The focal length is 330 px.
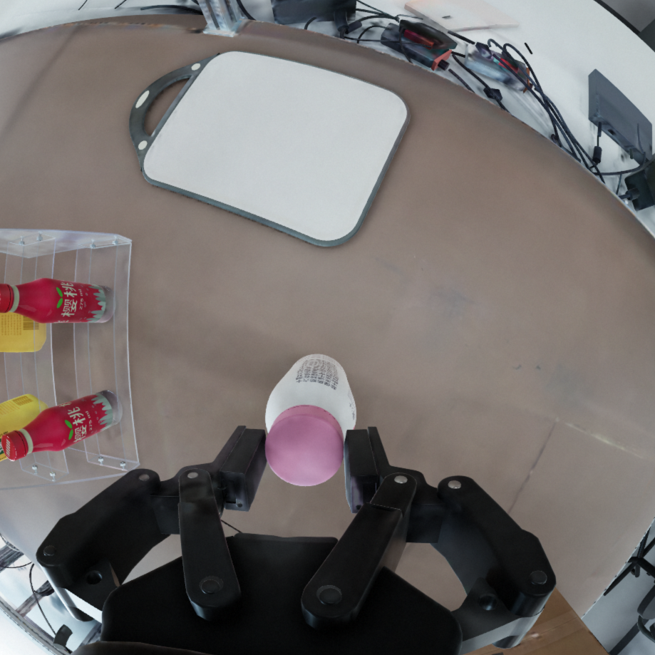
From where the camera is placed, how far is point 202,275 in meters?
0.38

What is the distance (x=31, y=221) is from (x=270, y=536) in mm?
618

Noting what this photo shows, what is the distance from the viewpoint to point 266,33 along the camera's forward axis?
1.206 ft

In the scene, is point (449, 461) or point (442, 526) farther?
point (449, 461)

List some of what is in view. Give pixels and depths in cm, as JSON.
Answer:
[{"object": "white cutting board", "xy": [311, 155], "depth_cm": 36.4}, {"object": "pale pink panel", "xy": [469, 12], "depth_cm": 36.6}]

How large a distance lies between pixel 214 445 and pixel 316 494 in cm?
14.4

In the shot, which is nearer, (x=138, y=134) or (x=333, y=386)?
(x=333, y=386)

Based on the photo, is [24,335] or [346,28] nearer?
[24,335]

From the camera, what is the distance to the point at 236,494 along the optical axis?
0.386 ft

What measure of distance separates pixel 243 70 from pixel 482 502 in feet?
1.75

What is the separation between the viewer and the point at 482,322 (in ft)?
1.24

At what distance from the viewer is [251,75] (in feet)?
1.19

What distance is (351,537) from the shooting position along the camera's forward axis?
72mm

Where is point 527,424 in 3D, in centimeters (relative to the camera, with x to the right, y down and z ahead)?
(27.0, 12.9, 37.8)

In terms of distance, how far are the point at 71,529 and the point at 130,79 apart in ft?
2.05

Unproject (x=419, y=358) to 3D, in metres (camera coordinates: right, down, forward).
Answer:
(0.108, 0.037, 0.378)

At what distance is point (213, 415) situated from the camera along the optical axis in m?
0.38

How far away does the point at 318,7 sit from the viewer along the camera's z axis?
1.144ft
